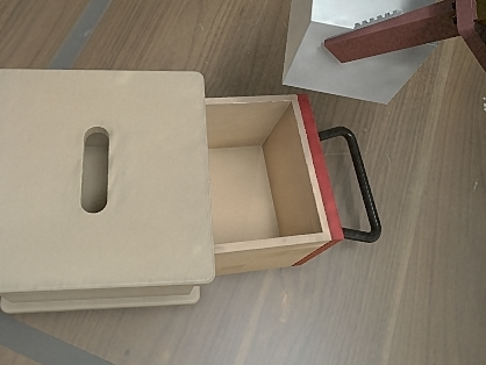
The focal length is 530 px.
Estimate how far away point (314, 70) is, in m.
0.307
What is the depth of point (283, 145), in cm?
43.0
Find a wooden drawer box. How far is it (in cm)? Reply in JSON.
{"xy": [119, 201], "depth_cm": 33.7}
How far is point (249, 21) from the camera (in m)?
0.555
